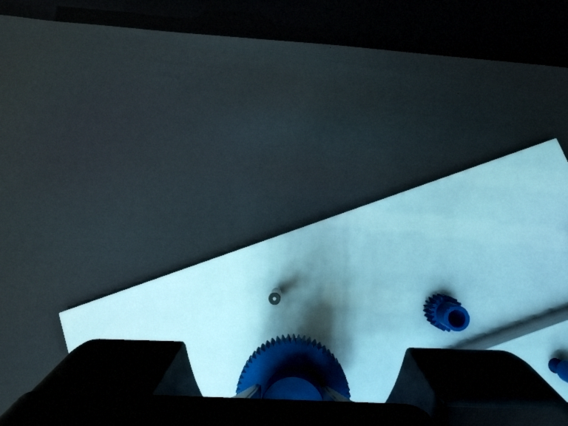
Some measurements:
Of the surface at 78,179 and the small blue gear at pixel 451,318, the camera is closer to the small blue gear at pixel 451,318.
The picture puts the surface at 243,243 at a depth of 20.3 cm.
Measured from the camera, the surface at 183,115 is 21.4 cm away.
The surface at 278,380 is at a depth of 13.8 cm.
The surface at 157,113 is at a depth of 21.5 cm.
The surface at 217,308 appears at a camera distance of 19.2 cm.
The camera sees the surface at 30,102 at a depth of 21.9 cm.
